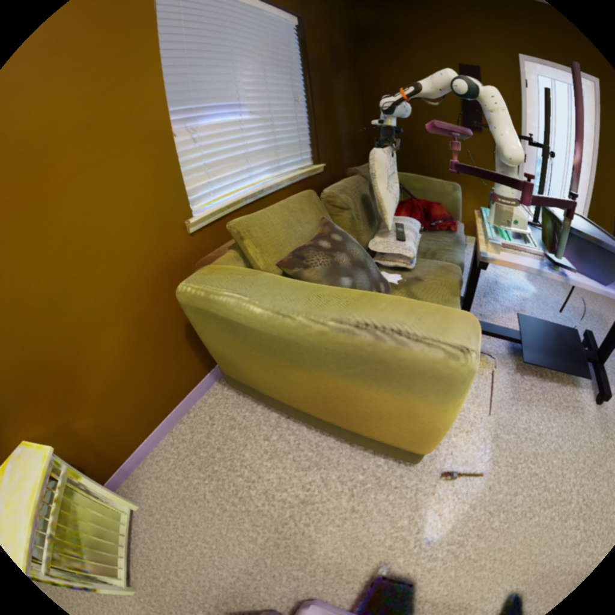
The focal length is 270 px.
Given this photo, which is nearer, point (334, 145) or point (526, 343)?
point (526, 343)

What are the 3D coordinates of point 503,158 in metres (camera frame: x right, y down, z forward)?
(0.778, -0.590, 0.746)

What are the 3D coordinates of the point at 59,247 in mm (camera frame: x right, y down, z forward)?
(-795, -193, 580)

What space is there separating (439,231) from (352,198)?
0.803 m

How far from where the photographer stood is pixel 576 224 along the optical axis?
0.626 meters

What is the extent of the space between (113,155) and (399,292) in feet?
4.334

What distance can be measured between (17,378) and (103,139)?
0.852 meters

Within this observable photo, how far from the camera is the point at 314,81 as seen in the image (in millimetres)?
1464

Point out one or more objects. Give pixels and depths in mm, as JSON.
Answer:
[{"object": "white pillow", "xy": [388, 181], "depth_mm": 1230}]

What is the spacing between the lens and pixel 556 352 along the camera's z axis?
3.369 feet

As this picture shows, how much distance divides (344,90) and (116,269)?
2.334m

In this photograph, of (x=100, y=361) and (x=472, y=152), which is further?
(x=472, y=152)

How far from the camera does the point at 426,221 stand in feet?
5.948

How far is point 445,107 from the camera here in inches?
73.87

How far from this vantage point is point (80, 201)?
0.604 m

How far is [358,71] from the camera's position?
1.983 meters

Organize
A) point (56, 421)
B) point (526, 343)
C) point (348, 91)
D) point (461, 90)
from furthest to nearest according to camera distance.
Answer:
point (348, 91) > point (526, 343) > point (461, 90) > point (56, 421)

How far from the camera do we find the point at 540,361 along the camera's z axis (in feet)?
3.341
